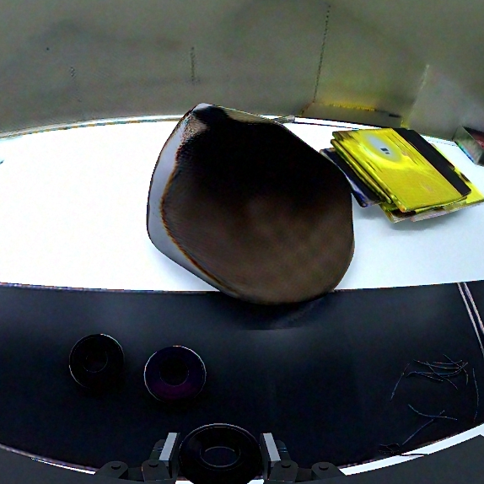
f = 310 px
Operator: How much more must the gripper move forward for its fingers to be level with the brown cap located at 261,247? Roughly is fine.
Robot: ~4 inches
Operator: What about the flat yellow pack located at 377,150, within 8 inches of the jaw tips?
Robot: no
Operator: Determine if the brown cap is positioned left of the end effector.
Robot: no
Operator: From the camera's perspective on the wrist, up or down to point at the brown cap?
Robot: up
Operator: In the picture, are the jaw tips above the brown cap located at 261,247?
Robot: no
